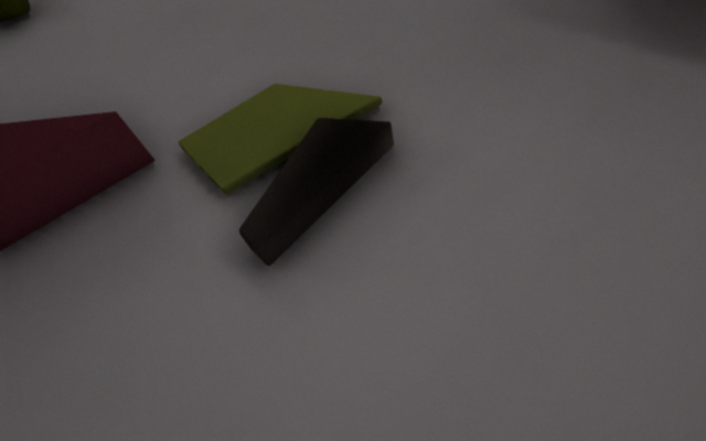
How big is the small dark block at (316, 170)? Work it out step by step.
Physical span ~ 4.0 cm
Edge pixels: (246, 241), (367, 120)
Span in pixels = sqrt((367 - 246)**2 + (241 - 120)**2) = 171 px
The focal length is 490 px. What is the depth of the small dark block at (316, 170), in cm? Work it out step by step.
Distance from the camera = focal length * physical span / span in pixels = 490 * 4.0 / 171 = 11.5 cm
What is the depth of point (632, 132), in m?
0.109
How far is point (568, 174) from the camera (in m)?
0.107
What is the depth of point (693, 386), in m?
0.080
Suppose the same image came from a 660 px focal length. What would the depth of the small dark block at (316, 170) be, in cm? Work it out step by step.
Distance from the camera = focal length * physical span / span in pixels = 660 * 4.0 / 171 = 15.4 cm
